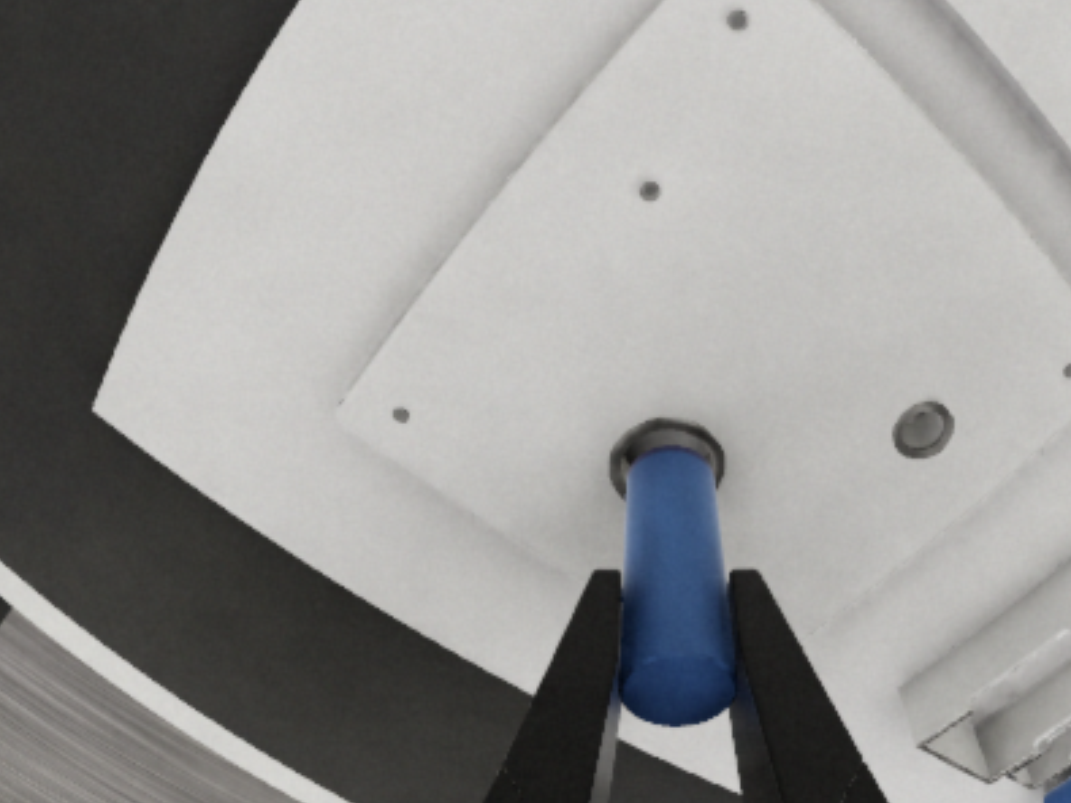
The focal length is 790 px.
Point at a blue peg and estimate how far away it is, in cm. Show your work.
Location: (681, 565)
Edge pixels: (623, 585), (725, 585)
Span in the image = 725 - 623 = 102 px
Actual span ≈ 1.5 cm
Distance from the camera = focal length * actual span / span in the image = 790 * 1.5 / 102 = 11.6 cm
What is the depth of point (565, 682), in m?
0.09
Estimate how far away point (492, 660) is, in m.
0.19
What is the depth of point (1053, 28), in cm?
10.8
